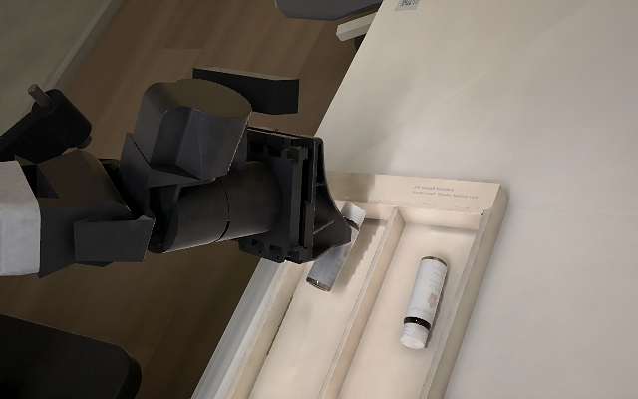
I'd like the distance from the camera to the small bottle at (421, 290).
Approx. 31.7 inches
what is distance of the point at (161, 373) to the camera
Approx. 73.6 inches
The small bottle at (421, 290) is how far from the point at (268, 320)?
Approx. 5.7 inches
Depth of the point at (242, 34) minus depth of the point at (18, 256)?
Approx. 69.8 inches
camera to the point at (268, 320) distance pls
Approx. 34.0 inches
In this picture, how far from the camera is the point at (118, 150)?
Approx. 91.9 inches
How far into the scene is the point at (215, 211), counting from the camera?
Approx. 27.1 inches
